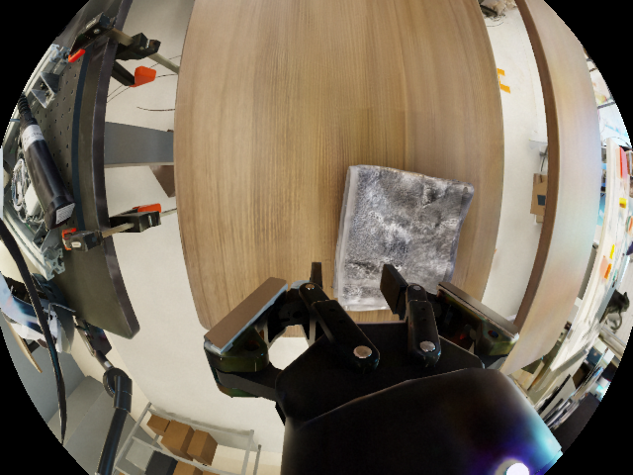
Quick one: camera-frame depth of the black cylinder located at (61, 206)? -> 138 mm
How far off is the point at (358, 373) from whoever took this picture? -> 65 mm
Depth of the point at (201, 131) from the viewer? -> 226 mm
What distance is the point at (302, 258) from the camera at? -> 269 mm
